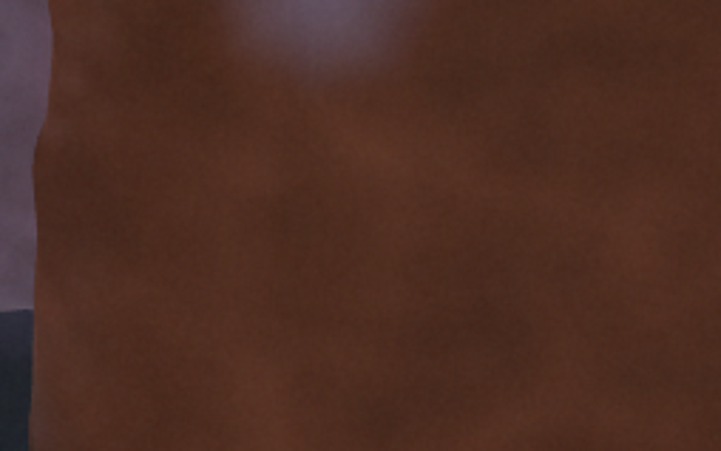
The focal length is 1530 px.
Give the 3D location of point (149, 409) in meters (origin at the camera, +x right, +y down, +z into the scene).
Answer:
(-0.019, 0.016, 0.135)

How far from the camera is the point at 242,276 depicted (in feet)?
0.416

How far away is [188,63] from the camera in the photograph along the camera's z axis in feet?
0.413

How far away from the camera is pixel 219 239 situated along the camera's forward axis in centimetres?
12.7

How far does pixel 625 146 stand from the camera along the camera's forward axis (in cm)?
12.4

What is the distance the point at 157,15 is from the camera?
0.126 m

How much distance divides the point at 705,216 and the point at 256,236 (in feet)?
0.122

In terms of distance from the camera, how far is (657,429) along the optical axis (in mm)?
131

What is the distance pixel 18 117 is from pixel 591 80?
102 millimetres

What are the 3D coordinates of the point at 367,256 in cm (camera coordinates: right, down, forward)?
(0.1, 0.3, 12.4)

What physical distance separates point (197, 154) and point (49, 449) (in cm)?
4.3

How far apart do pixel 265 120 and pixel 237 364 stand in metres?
0.021

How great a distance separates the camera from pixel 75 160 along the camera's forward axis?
0.467 ft

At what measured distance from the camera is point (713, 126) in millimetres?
124

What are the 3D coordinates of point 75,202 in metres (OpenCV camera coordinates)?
(-0.026, -0.002, 0.142)

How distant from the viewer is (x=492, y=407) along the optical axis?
12.7 cm
